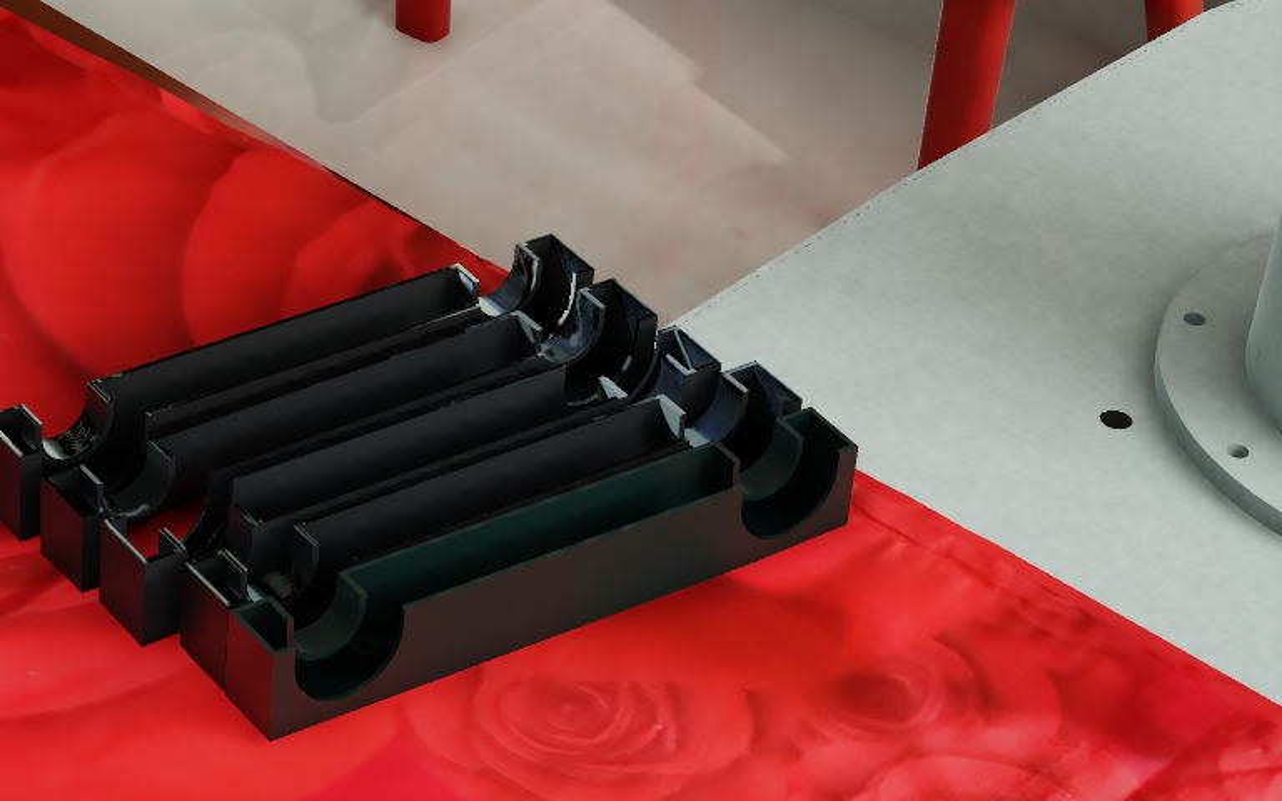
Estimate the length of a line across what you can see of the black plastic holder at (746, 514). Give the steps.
Actual span ≈ 3.7 cm
Opposite edges: (518, 509), (564, 632)
Span in pixels = √((564 − 518)² + (632 − 509)²) = 131 px
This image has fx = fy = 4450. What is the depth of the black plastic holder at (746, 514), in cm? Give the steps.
Depth = focal length × actual span ÷ span in pixels = 4450 × 3.7 ÷ 131 = 125.7 cm
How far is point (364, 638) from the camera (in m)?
1.214
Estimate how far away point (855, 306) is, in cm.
172.2
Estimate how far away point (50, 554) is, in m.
1.234
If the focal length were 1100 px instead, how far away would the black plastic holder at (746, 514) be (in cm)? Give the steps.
Depth = focal length × actual span ÷ span in pixels = 1100 × 3.7 ÷ 131 = 31.1 cm
